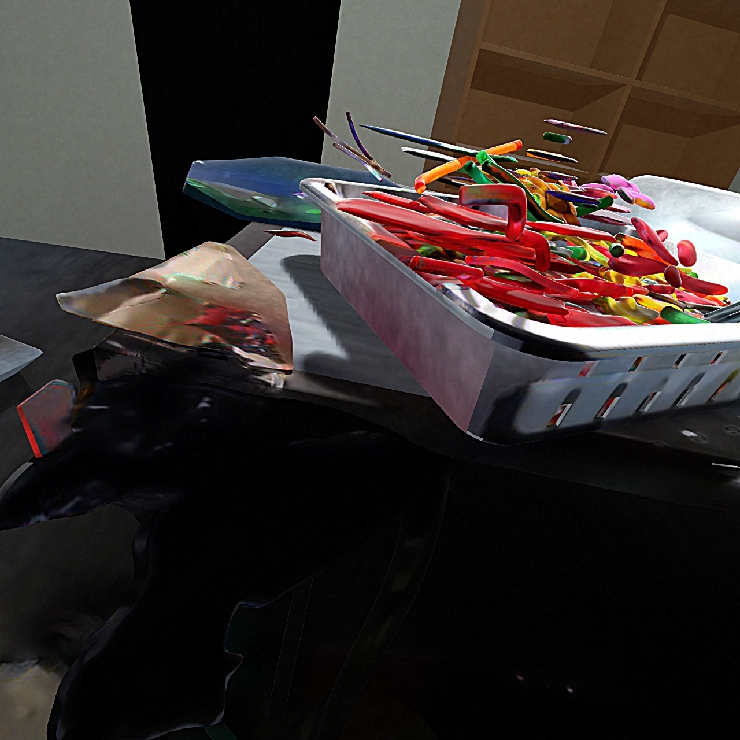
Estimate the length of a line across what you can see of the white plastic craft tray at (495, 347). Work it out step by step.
Actual size ≈ 28.1 cm
Opposite edges: (320, 251), (684, 415)
Apparent size = √((684 − 320)² + (415 − 251)²) = 399 px
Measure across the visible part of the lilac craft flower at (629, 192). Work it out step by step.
Actual size ≈ 3.7 cm
Opposite edges: (609, 175), (649, 209)
Apparent size = √((649 − 609)² + (209 − 175)²) = 52 px
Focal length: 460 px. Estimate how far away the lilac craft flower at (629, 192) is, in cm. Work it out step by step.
Distance from the camera = focal length × actual size / apparent size = 460 × 3.7 / 52 = 32.7 cm
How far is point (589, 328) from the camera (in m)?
0.193
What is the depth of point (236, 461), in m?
0.250
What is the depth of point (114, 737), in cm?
29.6
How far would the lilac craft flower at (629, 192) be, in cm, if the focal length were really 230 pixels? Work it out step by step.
Distance from the camera = focal length × actual size / apparent size = 230 × 3.7 / 52 = 16.4 cm
